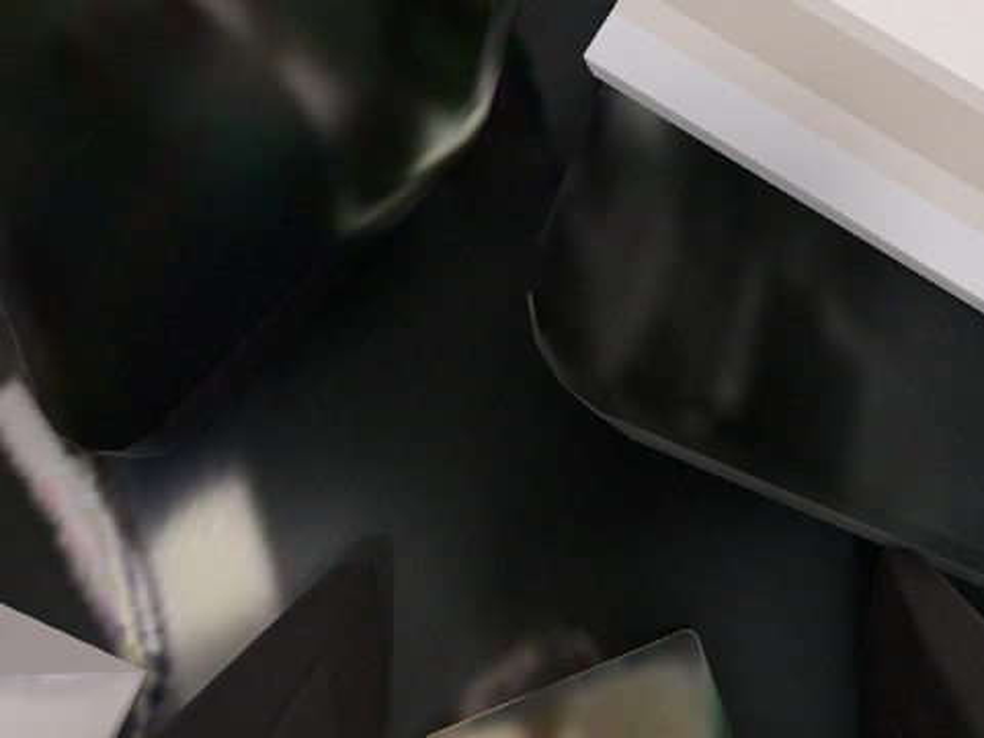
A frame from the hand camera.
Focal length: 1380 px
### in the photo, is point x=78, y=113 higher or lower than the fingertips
higher

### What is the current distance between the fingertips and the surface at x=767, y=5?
about 2.0 in

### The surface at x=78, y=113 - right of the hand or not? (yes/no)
no

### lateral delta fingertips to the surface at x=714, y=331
right by 0.3 in

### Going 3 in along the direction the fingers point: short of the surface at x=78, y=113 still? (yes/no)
no

